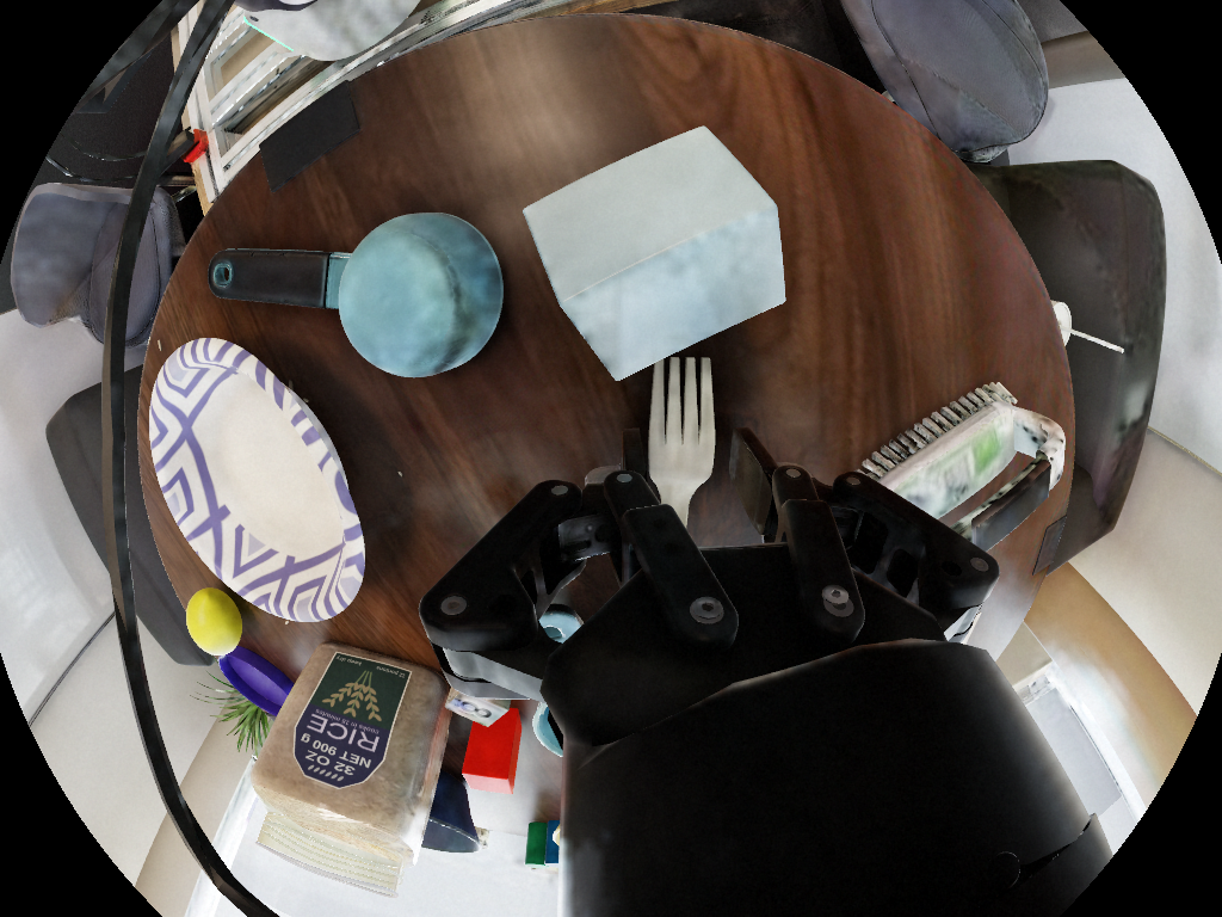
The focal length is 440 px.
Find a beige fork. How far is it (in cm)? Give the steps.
Position in the image: (682, 479)
Endpoints: (648, 442), (714, 442)
Size in pixels = 714 - 648 = 66 px
Physical size ≈ 2.6 cm
Depth = focal length * physical size / size in pixels = 440 * 2.6 / 66 = 17.3 cm
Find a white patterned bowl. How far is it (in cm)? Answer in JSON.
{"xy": [247, 484], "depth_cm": 18.8}
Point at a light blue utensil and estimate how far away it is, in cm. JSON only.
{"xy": [419, 276], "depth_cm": 11.7}
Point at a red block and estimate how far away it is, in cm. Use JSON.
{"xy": [487, 770], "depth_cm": 22.1}
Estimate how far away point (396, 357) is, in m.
0.13
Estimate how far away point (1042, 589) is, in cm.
89.6
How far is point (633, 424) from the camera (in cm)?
17.8
